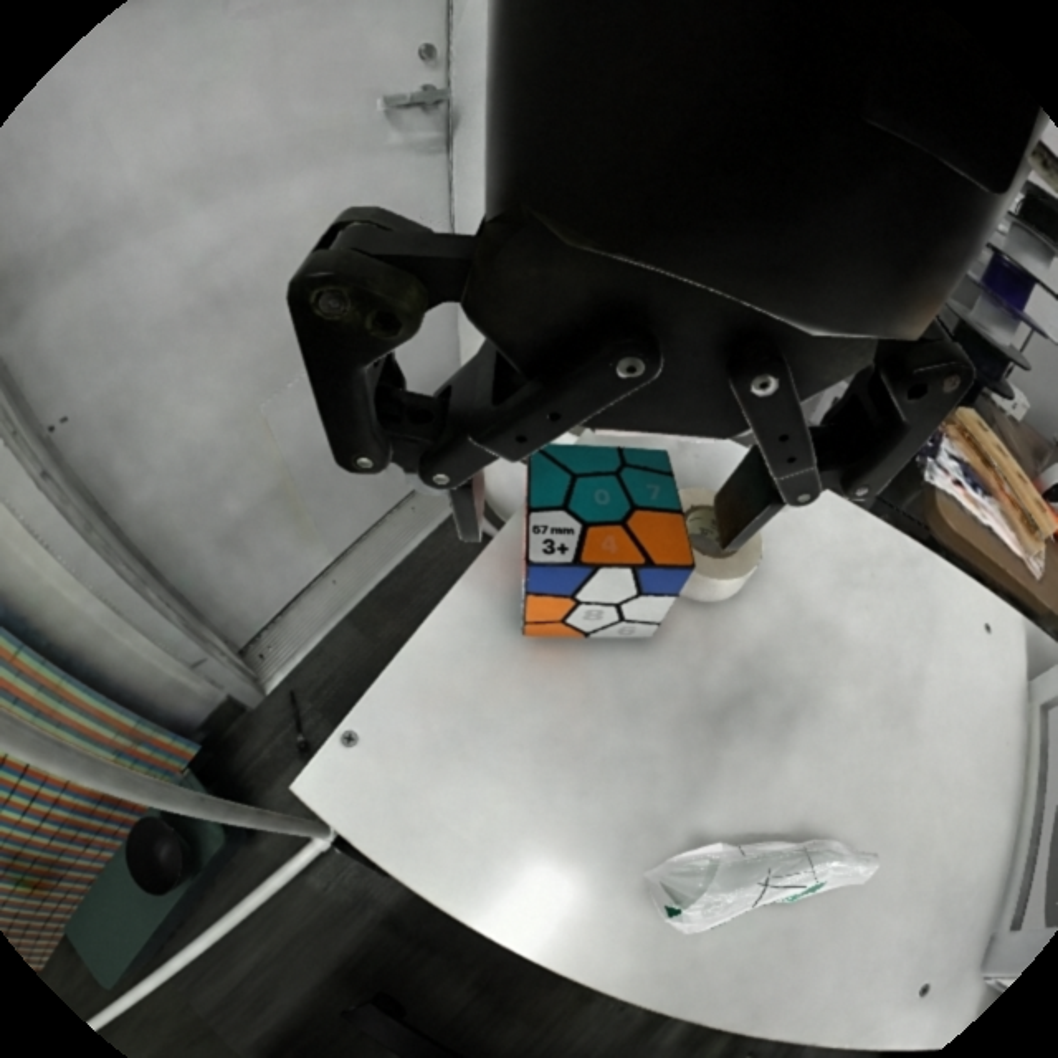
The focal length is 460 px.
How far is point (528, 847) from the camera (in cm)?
13.8
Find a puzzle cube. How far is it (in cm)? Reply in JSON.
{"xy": [600, 572], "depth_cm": 14.7}
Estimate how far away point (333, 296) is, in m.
0.061
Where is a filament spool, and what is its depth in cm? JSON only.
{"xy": [989, 324], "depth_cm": 41.1}
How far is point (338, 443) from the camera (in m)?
0.097
